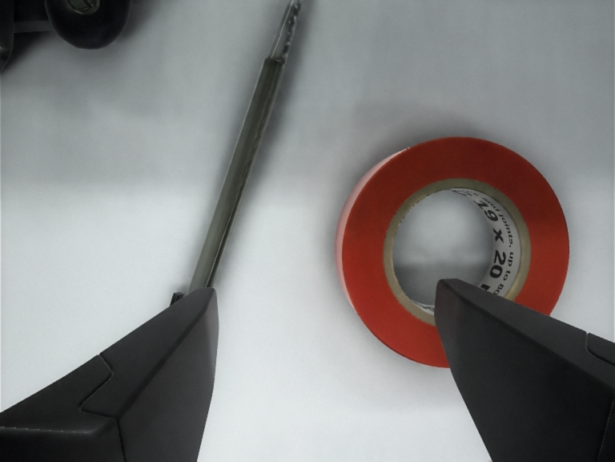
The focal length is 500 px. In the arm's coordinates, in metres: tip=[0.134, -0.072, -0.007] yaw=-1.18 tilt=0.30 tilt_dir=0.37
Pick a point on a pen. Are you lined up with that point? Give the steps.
Pen: at (228, 189)
Going straight down, the gripper lands at: (311, 273)
Error right in the picture: about -0.024 m
Error up in the picture: about 0.027 m
Picture right, in the arm's axes = (cos(yaw), sin(yaw)) = (cos(-1.18), sin(-1.18)) = (0.381, -0.925)
Picture up, in the arm's axes = (-sin(yaw), cos(yaw)) = (0.925, 0.381)
Move = error right * picture right + error up * picture up = -0.024 * (0.381, -0.925) + 0.027 * (0.925, 0.381) = (0.016, 0.032) m
Target = tip + move = (0.134, -0.072) + (0.016, 0.032) = (0.150, -0.040) m
Distance to move = sqrt(0.016^2 + 0.032^2) = 0.036 m
Lined up (within 0.02 m)? 0.036 >= 0.02, so no
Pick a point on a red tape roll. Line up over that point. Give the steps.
Red tape roll: at (533, 255)
Going straight down, the gripper lands at: (311, 273)
Error right in the picture: about 0.062 m
Error up in the picture: about 0.006 m
Picture right, in the arm's axes = (cos(yaw), sin(yaw)) = (cos(-1.18), sin(-1.18)) = (0.381, -0.925)
Picture up, in the arm's axes = (-sin(yaw), cos(yaw)) = (0.925, 0.381)
Move = error right * picture right + error up * picture up = 0.062 * (0.381, -0.925) + 0.006 * (0.925, 0.381) = (0.029, -0.055) m
Target = tip + move = (0.134, -0.072) + (0.029, -0.055) = (0.163, -0.127) m
Distance to move = sqrt(0.029^2 + (-0.055)^2) = 0.062 m
Already lined up (within 0.02 m)? 0.062 >= 0.02, so no
